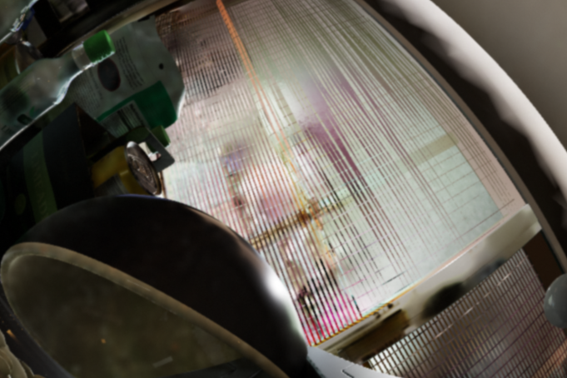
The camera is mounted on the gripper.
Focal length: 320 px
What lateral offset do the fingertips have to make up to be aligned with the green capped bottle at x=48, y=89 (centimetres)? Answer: 21.2 centimetres left
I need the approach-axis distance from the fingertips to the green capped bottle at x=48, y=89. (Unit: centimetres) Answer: 9.5 centimetres
